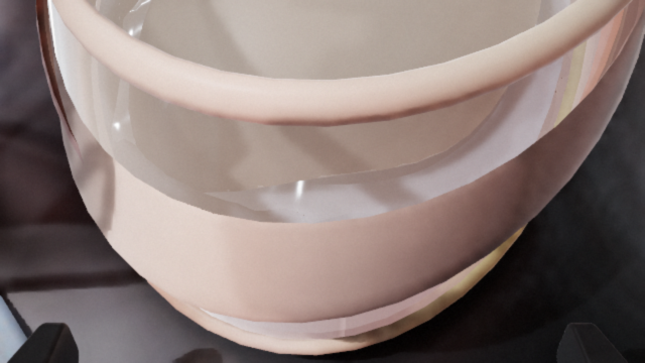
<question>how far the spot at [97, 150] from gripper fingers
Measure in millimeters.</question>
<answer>around 50 millimeters</answer>
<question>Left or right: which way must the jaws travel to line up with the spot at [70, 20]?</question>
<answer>left</answer>
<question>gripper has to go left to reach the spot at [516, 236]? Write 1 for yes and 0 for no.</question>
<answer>0</answer>
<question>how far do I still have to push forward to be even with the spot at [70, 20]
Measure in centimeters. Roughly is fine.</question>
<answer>around 2 centimeters</answer>
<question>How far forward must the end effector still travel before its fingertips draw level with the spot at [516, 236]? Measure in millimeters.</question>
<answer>around 27 millimeters</answer>
